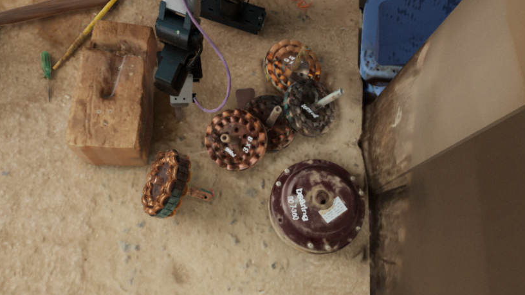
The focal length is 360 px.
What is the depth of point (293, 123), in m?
0.966
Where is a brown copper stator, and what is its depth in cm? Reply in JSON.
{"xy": [232, 134], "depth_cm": 93.8}
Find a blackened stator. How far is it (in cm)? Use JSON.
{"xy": [316, 116], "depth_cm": 100.0}
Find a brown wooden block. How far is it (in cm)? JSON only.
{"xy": [114, 118], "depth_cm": 84.0}
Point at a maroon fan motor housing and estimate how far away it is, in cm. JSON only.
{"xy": [326, 203], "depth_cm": 88.4}
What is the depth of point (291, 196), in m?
0.878
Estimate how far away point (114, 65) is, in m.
0.893
